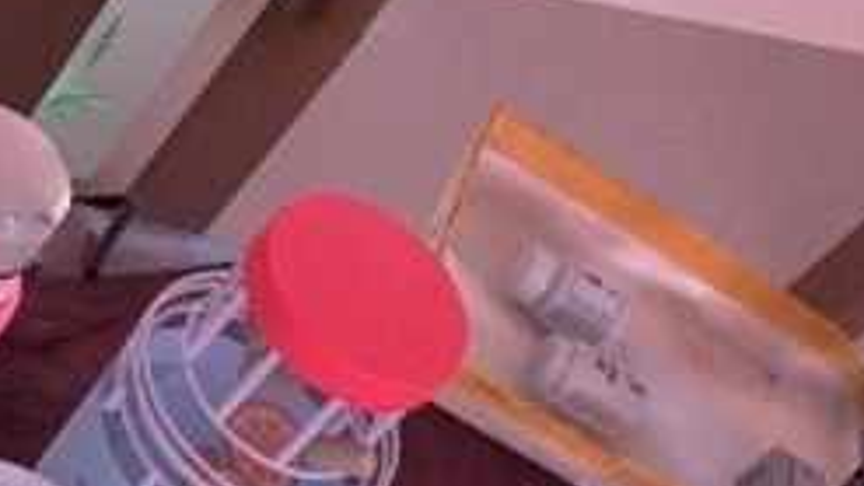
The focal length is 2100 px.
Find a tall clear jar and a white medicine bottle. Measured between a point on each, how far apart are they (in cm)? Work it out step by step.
Tall clear jar: pixel (176, 435), depth ~ 73.8 cm
White medicine bottle: pixel (599, 386), depth ~ 110.7 cm
Difference in the image plane ~ 22.9 cm
Depth difference = 110.7 - 73.8 = 36.9 cm
Distance = sqrt(difference in the image plane**2 + depth difference**2) = sqrt(22.9**2 + 36.9**2) = 43.4 cm
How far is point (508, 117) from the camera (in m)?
1.167
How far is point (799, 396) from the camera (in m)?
1.247
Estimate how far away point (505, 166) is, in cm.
119.2
